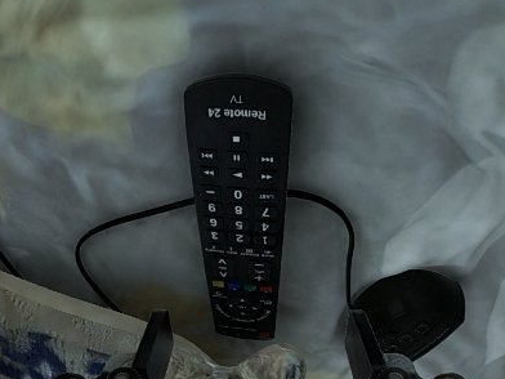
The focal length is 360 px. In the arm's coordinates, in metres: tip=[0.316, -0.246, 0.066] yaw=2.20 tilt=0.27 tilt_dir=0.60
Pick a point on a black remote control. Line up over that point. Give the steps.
Black remote control: at (253, 178)
Spot straight below the gripper: (259, 242)
Gap right in the picture: about -0.003 m
Gap up in the picture: about 0.043 m
Picture right, in the arm's axes = (cos(yaw), sin(yaw)) = (cos(2.20), sin(2.20)) = (-0.589, 0.808)
Picture up, in the arm's axes = (-sin(yaw), cos(yaw)) = (-0.808, -0.589)
Move = gap right * picture right + gap up * picture up = -0.003 * (-0.589, 0.808) + 0.043 * (-0.808, -0.589) = (-0.033, -0.028) m
Target = tip + move = (0.316, -0.246) + (-0.033, -0.028) = (0.283, -0.274) m
Distance to move = sqrt((-0.033)^2 + (-0.028)^2) = 0.043 m
Lined up to begin with (within 0.02 m)? 0.043 >= 0.02, so no
